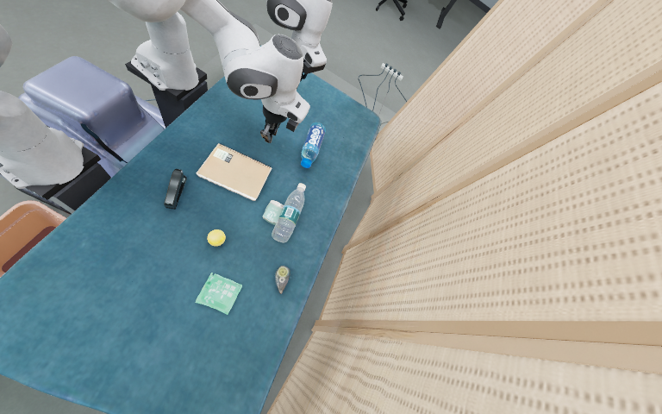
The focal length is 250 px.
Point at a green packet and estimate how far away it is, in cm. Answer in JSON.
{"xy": [227, 294], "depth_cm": 74.1}
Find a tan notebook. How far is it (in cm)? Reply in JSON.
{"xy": [245, 180], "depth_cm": 89.7}
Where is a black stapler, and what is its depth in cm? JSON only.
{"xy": [171, 200], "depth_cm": 75.9}
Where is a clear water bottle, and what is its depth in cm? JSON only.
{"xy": [284, 222], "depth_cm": 83.2}
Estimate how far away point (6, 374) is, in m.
0.54
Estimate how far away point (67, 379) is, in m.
0.57
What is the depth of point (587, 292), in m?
0.38
